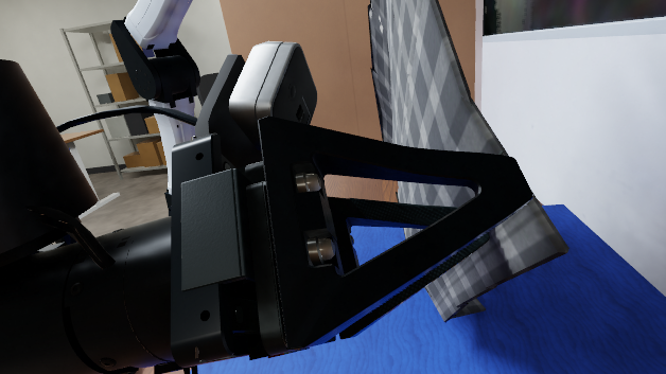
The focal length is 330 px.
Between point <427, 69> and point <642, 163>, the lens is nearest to point <427, 69>.
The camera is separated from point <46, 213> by eleven centimetres.
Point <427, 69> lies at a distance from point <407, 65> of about five centimetres.
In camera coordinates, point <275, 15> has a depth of one hundred six centimetres.
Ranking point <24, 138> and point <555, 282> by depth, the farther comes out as point <555, 282>.
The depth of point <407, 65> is twenty-three centimetres.
